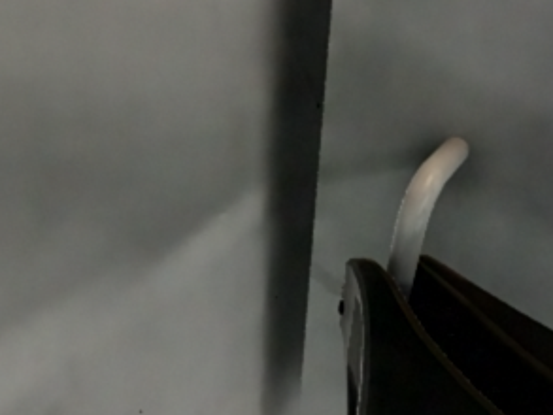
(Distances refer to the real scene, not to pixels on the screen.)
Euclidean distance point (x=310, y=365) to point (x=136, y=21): 6 in
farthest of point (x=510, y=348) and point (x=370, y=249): Point (x=370, y=249)
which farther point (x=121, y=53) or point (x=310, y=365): Point (x=310, y=365)
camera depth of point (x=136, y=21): 4 in
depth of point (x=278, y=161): 7 in
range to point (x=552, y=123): 4 in
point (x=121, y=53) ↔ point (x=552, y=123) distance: 4 in
